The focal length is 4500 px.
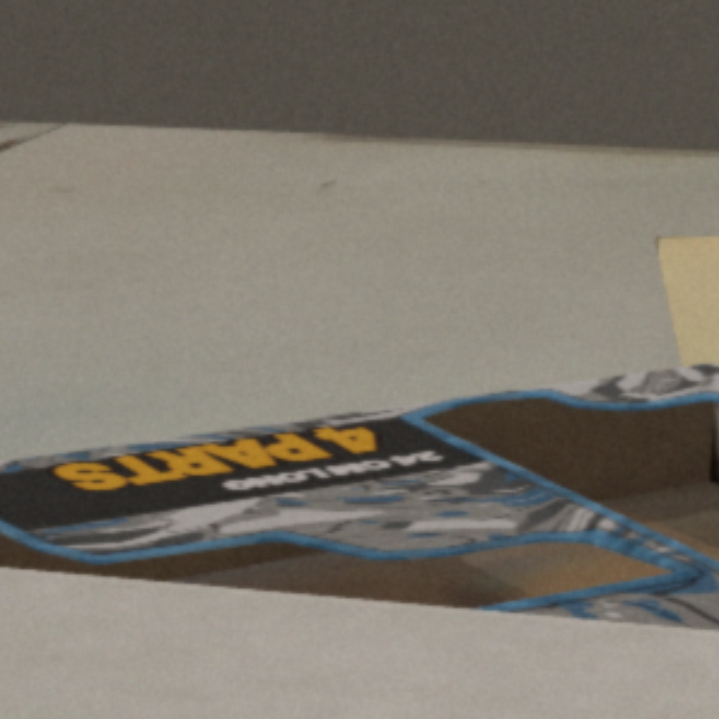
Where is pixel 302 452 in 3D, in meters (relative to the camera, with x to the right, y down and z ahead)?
(-0.011, 0.018, 0.876)

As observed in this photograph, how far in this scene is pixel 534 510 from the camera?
83.7 centimetres

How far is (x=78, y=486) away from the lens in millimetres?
855

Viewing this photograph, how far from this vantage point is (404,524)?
830 millimetres

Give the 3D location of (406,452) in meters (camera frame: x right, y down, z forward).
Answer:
(0.009, 0.018, 0.875)

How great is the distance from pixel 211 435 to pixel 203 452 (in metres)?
0.012

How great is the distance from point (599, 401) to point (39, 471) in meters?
0.120

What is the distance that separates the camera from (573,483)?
3.065 ft

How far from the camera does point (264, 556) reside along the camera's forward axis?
0.904 m

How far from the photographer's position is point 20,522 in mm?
832

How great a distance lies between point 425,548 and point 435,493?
1.39 inches

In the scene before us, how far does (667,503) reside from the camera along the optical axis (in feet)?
3.070

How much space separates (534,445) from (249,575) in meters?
0.069

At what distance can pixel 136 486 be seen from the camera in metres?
0.854

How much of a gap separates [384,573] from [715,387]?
81 millimetres

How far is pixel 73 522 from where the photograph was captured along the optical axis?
83.2 cm

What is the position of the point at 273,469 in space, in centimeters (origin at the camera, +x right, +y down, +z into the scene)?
(-1.6, 2.1, 86.5)
